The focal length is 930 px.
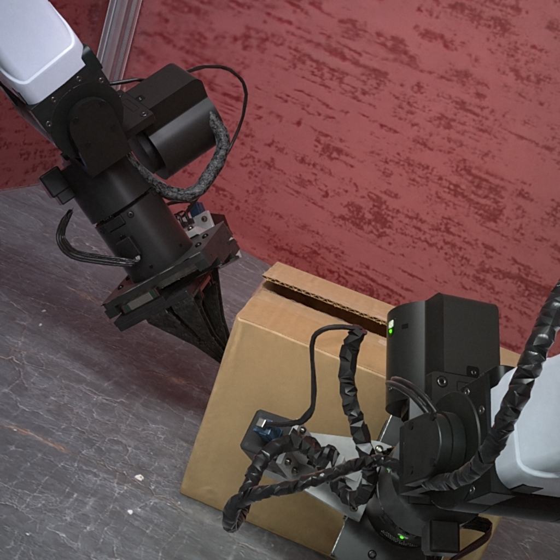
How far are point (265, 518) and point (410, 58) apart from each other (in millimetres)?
606

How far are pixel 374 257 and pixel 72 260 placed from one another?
37.7cm

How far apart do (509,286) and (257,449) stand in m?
0.572

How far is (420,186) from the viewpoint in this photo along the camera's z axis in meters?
1.127

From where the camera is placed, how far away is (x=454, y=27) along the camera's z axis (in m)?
1.066

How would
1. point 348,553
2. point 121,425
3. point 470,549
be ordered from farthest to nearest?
point 121,425
point 348,553
point 470,549

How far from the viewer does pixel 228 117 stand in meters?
1.248

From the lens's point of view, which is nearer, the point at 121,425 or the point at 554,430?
the point at 554,430

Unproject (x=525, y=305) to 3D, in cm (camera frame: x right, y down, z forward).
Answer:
(28.7, 3.0, 109.5)

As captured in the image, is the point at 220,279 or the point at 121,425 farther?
the point at 220,279

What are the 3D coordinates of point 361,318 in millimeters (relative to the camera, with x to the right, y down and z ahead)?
(69, 32, 791)

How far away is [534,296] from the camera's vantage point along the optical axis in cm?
108.6

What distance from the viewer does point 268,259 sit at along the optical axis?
1267 millimetres

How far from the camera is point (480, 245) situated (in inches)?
43.53

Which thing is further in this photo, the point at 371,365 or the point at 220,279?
the point at 220,279

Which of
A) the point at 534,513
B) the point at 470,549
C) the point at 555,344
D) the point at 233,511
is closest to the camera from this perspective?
the point at 534,513

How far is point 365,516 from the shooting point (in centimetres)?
59.8

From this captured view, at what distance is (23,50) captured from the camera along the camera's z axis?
0.599 m

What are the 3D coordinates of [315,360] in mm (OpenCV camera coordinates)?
(25, 57, 670)

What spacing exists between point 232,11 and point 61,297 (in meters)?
0.472

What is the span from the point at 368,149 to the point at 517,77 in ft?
0.658

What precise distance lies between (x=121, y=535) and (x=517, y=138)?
25.23 inches

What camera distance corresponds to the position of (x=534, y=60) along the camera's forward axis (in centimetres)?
102.9
